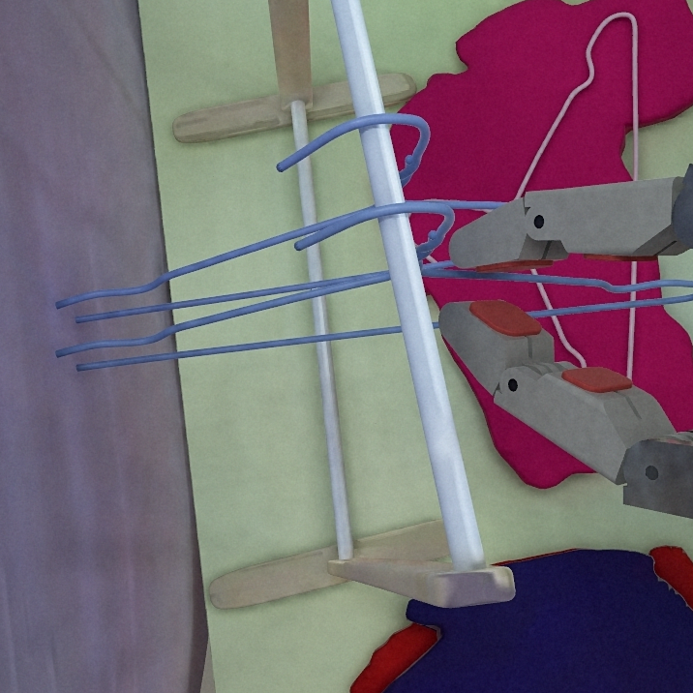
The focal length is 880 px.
Input: distance camera pixel (455, 1)
a: 2.901 meters
b: 1.588 meters
c: 0.869 meters
d: 0.476 meters
Output: c
Input: distance camera the pink wire hanger at pixel (635, 45)
a: 0.486 meters
b: 2.315 meters
c: 0.817 meters
d: 1.376 meters
Output: c
Input: distance camera the wooden drying rack at pixel (483, 582)
a: 0.657 meters
b: 0.302 meters
Output: b
Input: distance camera the blue wire hanger at pixel (300, 244)
a: 0.365 meters
b: 0.171 meters
Output: a
Input: distance camera pixel (75, 670)
a: 0.421 meters
b: 0.276 meters
c: 0.119 meters
d: 0.181 meters
Output: a
Input: distance camera pixel (38, 79)
a: 1.723 meters
b: 3.065 meters
c: 0.968 meters
d: 0.544 meters
Output: d
Input: What's the spatial distance between the pink wire hanger at pixel (635, 45) and the blue wire hanger at pixel (300, 244)?
a: 0.303 meters
b: 0.583 meters
Output: b
Input: I'm wondering how far pixel (75, 670) is from the wooden drying rack at pixel (483, 582).
a: 0.112 meters
b: 0.225 meters
Output: b
